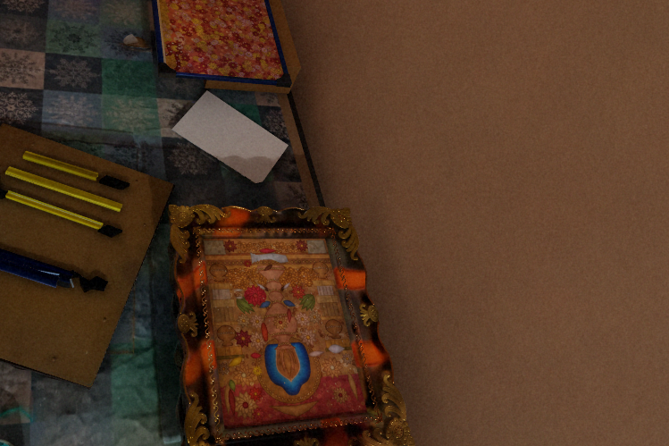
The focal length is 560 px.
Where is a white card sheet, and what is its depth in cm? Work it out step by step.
Pixel: (214, 114)
Endpoints: (188, 109), (273, 166)
Span in pixels = sqrt((273 - 188)^2 + (166 - 109)^2) = 102 px
Actual span ≈ 19.0 cm
Distance = focal length * actual span / span in pixels = 560 * 19.0 / 102 = 104.3 cm
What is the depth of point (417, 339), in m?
0.816
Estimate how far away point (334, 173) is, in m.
1.082
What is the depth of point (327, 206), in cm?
110.8
